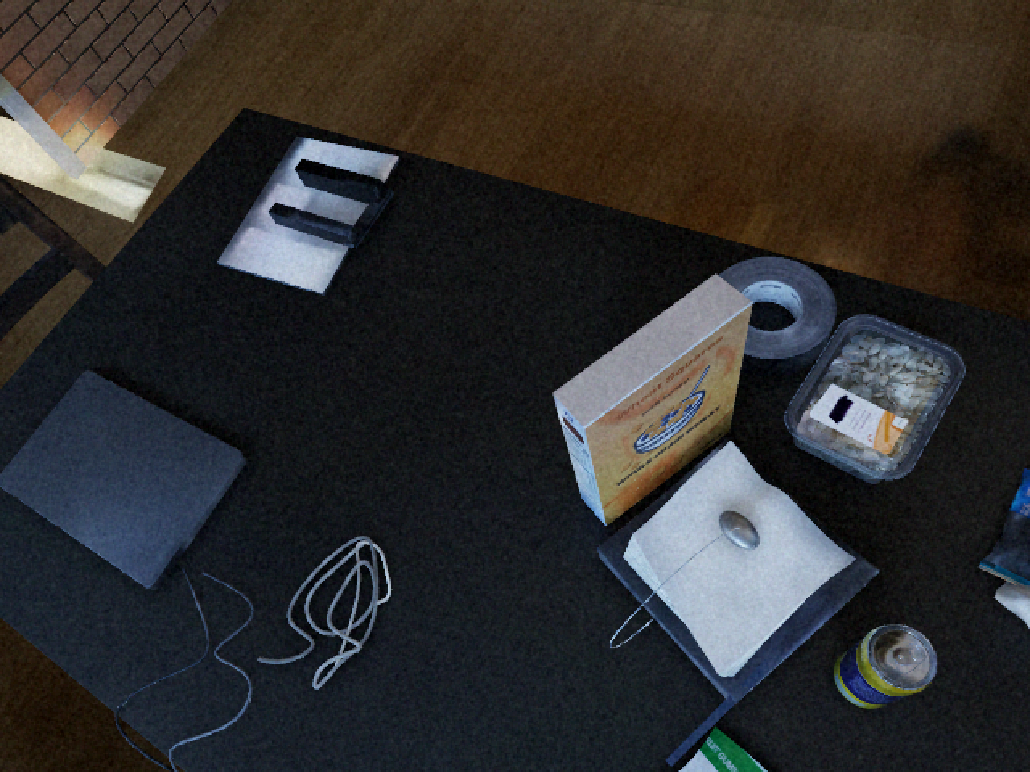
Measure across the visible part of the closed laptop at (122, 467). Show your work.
Physical size ≈ 21.6 cm
Edge pixels: (74, 538), (164, 409)
Size in the image = √((164 − 74)² + (538 − 409)²) = 157 px
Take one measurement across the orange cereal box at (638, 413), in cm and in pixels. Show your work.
Physical size ≈ 22.0 cm
Edge pixels: (573, 464), (748, 330)
Size in the image = √((748 − 573)² + (464 − 330)²) = 220 px
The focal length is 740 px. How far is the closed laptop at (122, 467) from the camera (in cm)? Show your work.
Depth = focal length × physical size ÷ size in the image = 740 × 21.6 ÷ 157 = 101.8 cm
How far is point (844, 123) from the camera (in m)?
2.02
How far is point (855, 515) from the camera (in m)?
0.84
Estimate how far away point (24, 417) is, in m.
1.19
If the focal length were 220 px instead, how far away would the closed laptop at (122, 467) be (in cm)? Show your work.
Depth = focal length × physical size ÷ size in the image = 220 × 21.6 ÷ 157 = 30.3 cm
